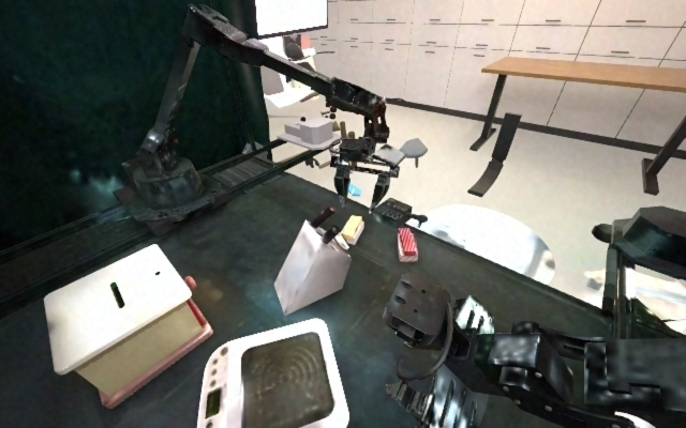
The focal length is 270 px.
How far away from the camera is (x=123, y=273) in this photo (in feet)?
1.368

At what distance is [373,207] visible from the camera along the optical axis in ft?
1.933

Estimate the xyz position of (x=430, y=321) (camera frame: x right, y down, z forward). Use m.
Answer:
(0.071, 0.088, 0.223)

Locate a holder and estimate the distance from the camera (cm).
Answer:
(307, 268), 45.0 cm

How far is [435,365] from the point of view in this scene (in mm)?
184

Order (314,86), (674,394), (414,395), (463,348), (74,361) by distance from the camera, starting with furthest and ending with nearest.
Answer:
(314,86), (74,361), (414,395), (463,348), (674,394)

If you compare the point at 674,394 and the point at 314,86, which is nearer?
the point at 674,394

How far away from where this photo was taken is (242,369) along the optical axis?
37.6 cm

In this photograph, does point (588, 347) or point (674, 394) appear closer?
point (674, 394)

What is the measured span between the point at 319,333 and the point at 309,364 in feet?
0.153

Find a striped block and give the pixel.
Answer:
(409, 245)

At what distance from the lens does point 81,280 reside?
40.8 centimetres

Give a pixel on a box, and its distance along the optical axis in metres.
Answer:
[137,301], 0.376 metres

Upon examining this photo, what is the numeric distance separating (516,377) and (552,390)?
2.5cm

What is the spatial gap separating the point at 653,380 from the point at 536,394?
6.0 centimetres

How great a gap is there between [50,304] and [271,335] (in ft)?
0.990

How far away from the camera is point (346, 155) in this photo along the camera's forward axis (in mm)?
506

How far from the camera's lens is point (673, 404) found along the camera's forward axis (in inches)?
5.55

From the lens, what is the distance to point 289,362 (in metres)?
0.383

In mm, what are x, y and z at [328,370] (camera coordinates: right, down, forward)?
(-20, 214, 373)
